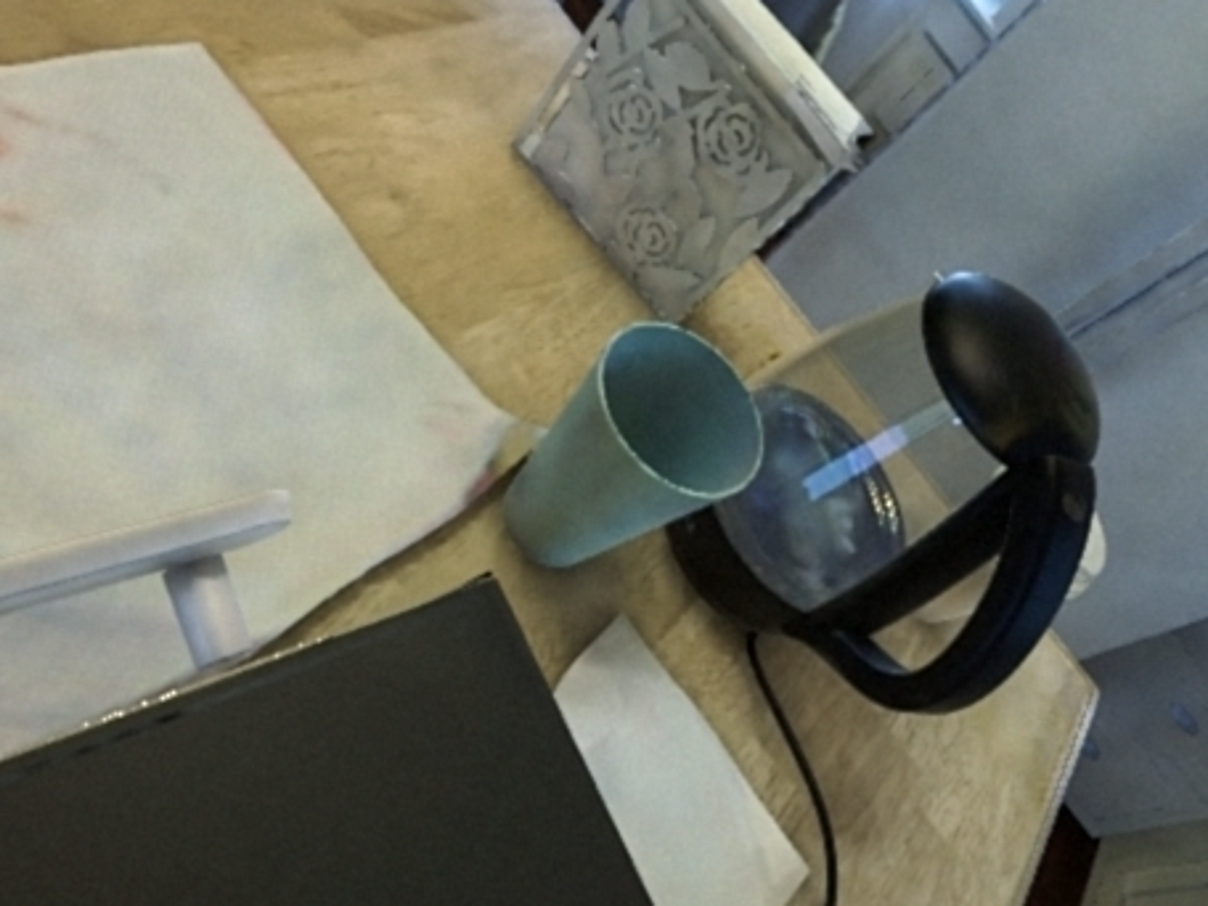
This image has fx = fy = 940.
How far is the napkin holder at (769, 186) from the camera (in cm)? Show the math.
Physical span ≈ 16.0 cm
Edge pixels: (582, 39), (760, 246)
Span in pixels = sqrt((760 - 582)^2 + (246 - 39)^2) = 273 px
Distance from the camera = focal length * physical span / span in pixels = 940 * 16.0 / 273 = 55.1 cm
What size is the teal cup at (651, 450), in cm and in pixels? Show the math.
Physical span ≈ 13.2 cm
Edge pixels: (574, 564), (719, 352)
Span in pixels = sqrt((719 - 574)^2 + (564 - 352)^2) = 257 px
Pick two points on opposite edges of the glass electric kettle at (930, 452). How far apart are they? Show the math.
Physical span ≈ 21.1 cm
Edge pixels: (806, 645), (1031, 297)
Span in pixels = sqrt((1031 - 806)^2 + (645 - 297)^2) = 414 px
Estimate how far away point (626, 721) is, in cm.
47.7
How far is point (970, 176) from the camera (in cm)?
141.5
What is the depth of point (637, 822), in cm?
45.8
